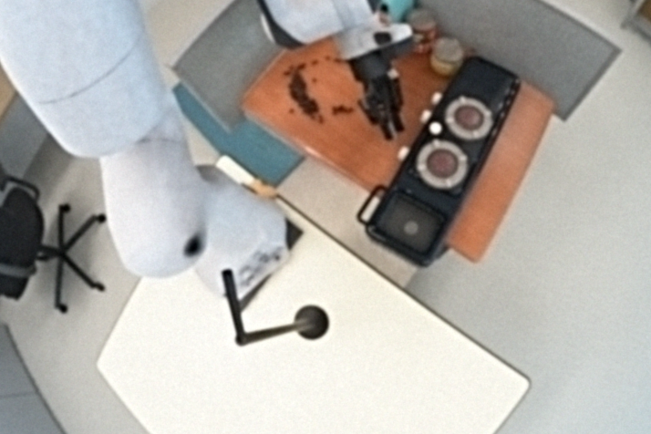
Check whether the width of the black stove at (x=476, y=98) is under 300mm.
yes

If I'm looking through this camera, how far away is the black stove at (x=476, y=98), in millimetres?
646mm

